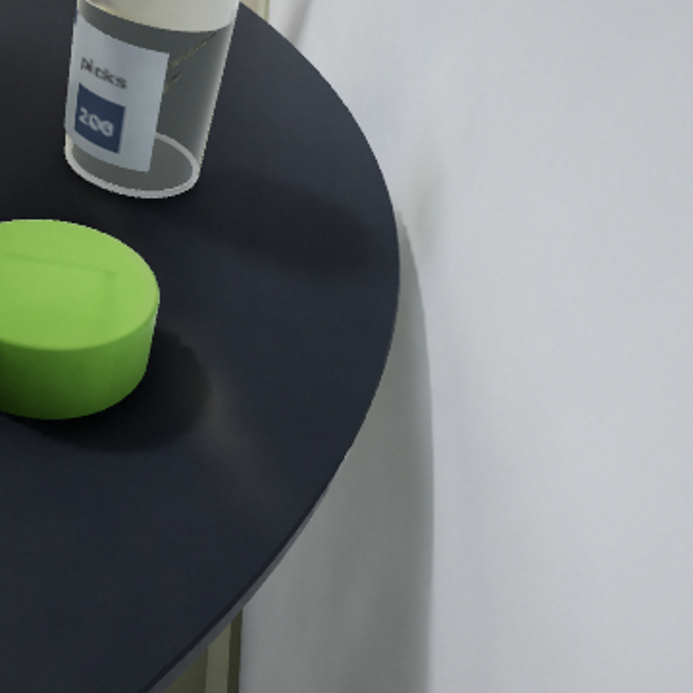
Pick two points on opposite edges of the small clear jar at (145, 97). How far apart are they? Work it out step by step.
Real span ~ 4.5 cm
Opposite edges: (67, 90), (215, 104)
Span in pixels = sqrt((215 - 67)**2 + (104 - 90)**2) = 149 px
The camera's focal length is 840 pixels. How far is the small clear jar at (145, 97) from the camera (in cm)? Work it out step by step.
Distance = focal length * real span / span in pixels = 840 * 4.5 / 149 = 25.4 cm
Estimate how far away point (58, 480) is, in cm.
18.1
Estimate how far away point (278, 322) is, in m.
0.243
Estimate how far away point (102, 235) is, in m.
0.212
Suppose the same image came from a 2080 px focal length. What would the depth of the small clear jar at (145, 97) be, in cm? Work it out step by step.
Distance = focal length * real span / span in pixels = 2080 * 4.5 / 149 = 62.8 cm
